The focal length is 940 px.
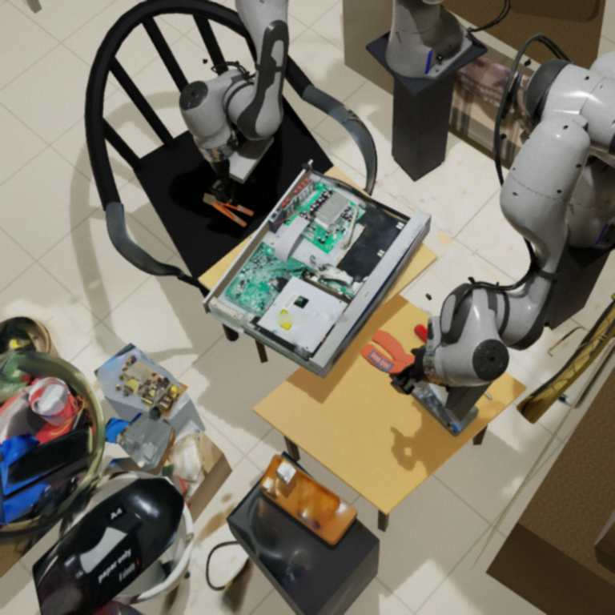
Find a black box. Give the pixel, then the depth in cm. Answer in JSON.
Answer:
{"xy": [281, 539], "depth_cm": 197.8}

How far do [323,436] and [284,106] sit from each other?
934 millimetres

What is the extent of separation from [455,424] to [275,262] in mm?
542

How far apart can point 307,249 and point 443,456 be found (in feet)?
1.83

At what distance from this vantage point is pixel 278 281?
6.903 feet

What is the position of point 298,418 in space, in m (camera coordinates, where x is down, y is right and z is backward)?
(0.247, -0.021, -2.091)

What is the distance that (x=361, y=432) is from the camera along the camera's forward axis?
81.41 inches

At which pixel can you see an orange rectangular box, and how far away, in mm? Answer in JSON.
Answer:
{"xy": [338, 515], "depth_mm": 1956}

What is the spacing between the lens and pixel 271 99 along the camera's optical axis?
6.397ft

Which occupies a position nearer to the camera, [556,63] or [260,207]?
[556,63]

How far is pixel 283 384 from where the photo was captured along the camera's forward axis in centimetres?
212.9

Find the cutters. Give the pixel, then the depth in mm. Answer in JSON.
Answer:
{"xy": [235, 218], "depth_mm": 2347}

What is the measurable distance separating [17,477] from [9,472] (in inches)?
0.96

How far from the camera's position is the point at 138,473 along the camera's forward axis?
7.227 ft

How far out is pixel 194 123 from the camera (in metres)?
1.99

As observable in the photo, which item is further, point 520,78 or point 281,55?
point 281,55

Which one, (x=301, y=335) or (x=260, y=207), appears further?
(x=260, y=207)

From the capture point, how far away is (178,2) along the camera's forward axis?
227.3 centimetres

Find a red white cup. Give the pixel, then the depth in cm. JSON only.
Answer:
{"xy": [62, 403], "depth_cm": 235.1}

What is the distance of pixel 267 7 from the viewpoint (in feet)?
6.10

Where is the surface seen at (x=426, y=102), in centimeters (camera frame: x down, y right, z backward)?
(-54.1, 31.5, -248.2)
